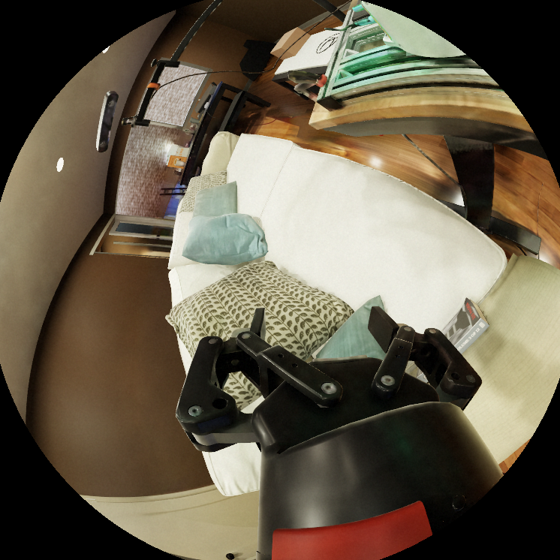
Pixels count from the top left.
Tell me the distance between the camera and the gray rectangular box at column 468, row 332.
Answer: The z-distance from the camera to the gray rectangular box at column 468, row 332 is 228 millimeters.
What's the camera depth reading for the blue pillow at column 204, row 239?
Answer: The z-distance from the camera to the blue pillow at column 204, row 239 is 881 millimeters.
Compute the depth difference, the spot at pixel column 307, row 234 minus the spot at pixel column 389, row 205.
Answer: The additional distance from the camera to the spot at pixel column 307, row 234, beyond the spot at pixel column 389, row 205, is 252 millimeters.
Where along the depth axis is the spot at pixel column 326, row 278, counting from the camera?
Answer: From the lens, the spot at pixel column 326, row 278 is about 622 millimeters away.
